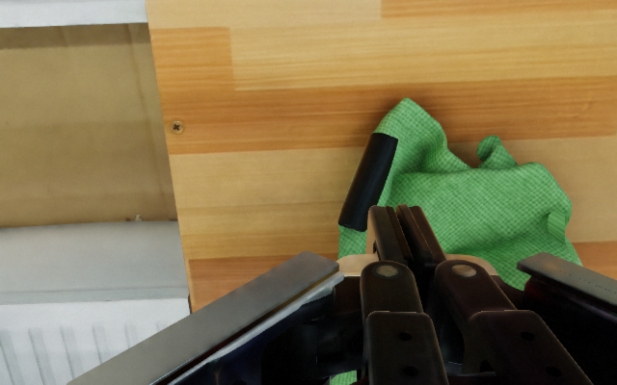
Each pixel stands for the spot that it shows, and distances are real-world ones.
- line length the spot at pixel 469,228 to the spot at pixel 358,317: 162 millimetres.
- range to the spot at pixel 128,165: 389 millimetres.
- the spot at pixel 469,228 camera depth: 269 millimetres.
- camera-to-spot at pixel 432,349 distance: 94 millimetres.
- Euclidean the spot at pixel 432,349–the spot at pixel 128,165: 330 millimetres.
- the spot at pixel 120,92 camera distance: 360 millimetres.
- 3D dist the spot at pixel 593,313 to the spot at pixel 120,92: 314 millimetres.
